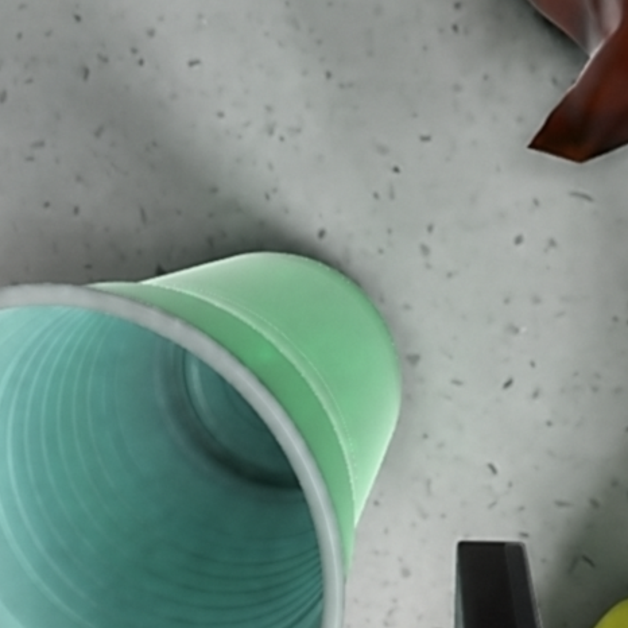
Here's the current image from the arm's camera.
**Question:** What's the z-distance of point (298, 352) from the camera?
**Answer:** 285 mm

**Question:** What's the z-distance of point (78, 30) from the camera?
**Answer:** 364 mm

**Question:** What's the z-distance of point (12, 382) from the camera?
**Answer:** 308 mm

